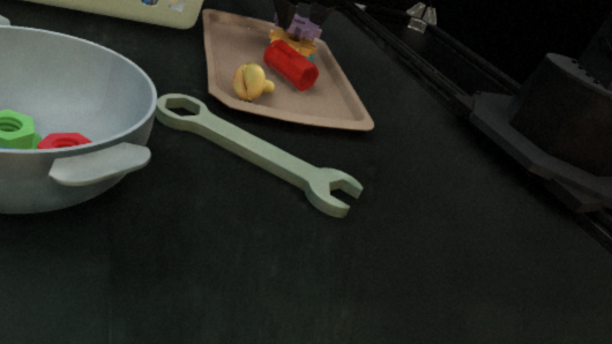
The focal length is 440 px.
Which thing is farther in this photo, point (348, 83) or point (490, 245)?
point (348, 83)

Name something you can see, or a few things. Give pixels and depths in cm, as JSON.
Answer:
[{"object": "red cylinder", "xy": [288, 66], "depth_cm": 41.8}, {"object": "purple gear", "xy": [307, 27], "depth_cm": 46.8}, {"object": "pale green toy", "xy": [297, 172], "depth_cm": 30.3}]

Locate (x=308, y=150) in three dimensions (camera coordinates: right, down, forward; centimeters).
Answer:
(0.2, -1.7, 35.1)

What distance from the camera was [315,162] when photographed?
0.341 m

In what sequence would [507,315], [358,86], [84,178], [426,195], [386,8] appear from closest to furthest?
[84,178], [507,315], [426,195], [358,86], [386,8]

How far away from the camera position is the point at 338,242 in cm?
27.5

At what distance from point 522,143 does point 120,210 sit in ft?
1.203

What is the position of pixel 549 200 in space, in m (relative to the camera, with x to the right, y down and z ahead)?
(0.236, 0.027, 0.421)

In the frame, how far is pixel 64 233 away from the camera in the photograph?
21.8cm

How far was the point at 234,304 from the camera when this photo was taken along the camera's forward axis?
0.709 feet

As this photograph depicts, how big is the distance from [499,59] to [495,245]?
516 millimetres

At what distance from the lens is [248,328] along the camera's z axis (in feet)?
0.683

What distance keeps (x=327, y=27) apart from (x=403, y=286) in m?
0.478

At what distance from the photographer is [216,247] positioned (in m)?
0.241

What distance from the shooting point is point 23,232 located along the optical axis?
211 millimetres

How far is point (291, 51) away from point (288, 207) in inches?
7.78

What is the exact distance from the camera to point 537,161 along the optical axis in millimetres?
401

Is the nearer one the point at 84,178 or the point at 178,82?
the point at 84,178
